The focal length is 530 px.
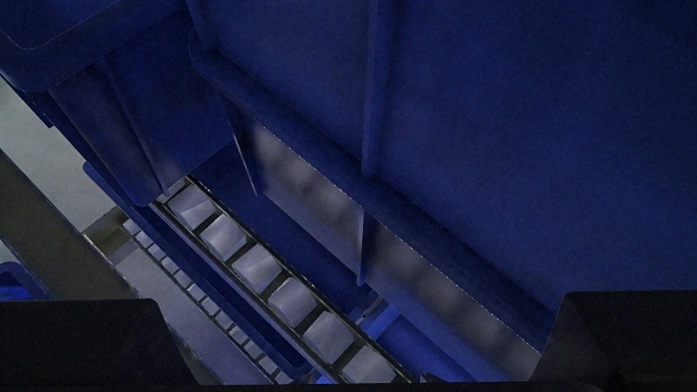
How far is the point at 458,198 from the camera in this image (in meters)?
0.203

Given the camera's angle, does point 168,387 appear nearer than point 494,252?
Yes

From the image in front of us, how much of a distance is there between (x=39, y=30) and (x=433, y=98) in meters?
0.449

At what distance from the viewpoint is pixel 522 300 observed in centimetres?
21.6

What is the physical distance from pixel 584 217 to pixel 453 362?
0.800 m

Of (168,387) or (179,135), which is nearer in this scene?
(168,387)

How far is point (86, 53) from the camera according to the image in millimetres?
253

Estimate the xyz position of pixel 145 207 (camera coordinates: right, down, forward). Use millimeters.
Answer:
(-387, 22, 1003)

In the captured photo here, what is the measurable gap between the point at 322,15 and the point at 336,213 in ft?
0.509

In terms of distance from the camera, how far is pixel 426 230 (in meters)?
0.229

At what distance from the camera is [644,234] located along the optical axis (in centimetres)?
14.5

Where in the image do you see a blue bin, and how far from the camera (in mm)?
(415, 285), 308 mm

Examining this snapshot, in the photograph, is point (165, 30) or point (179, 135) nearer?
point (165, 30)

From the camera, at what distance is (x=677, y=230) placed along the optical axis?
5.35 inches

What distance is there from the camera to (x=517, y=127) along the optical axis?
0.152m

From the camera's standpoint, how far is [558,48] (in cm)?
12.3

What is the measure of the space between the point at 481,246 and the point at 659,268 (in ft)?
0.245

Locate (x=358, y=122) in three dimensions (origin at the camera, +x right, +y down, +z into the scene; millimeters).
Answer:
(4, -31, 218)
